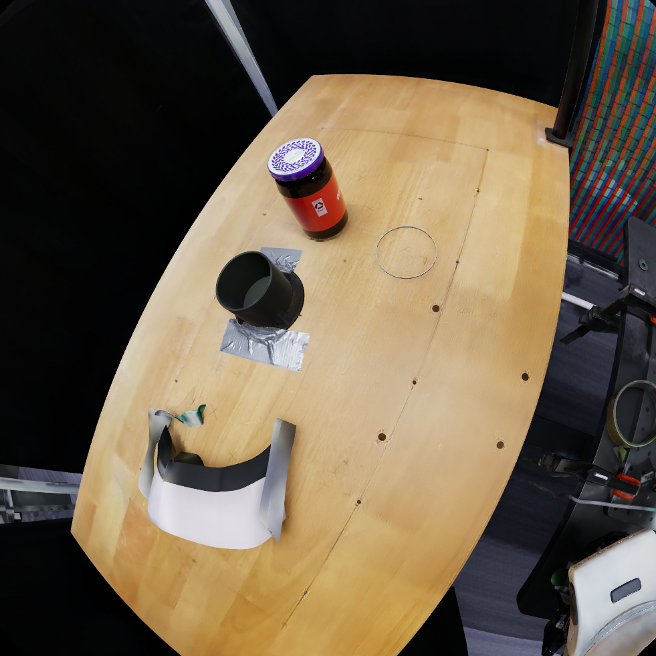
**Based on this photo, what's the distance between the curved white shell seen at (182,488) and point (560,579) in metres? A rough figure will do. Leave out the unit.**
0.44

**What's the distance to point (509,246) from the camera position in metres? A rough figure will do. Leave out the unit.**
0.34

**Do you think point (554,351) or point (560,579) is closer to the camera?**
point (560,579)

**I'd like the distance from the camera to the curved white shell seen at (182,488). I need it in metres. A rough figure will do. Leave out the unit.**
0.28

**Ranking point (380,448) and point (532,513) by distance from the camera, which comes out farther?**
point (532,513)

**How far is point (554,351) to point (166,47) in metres? A rough figure will do. Leave out the unit.**
1.61

**What is the depth value of point (166,47) in metres? A rough figure will do. Leave out the unit.**
0.45

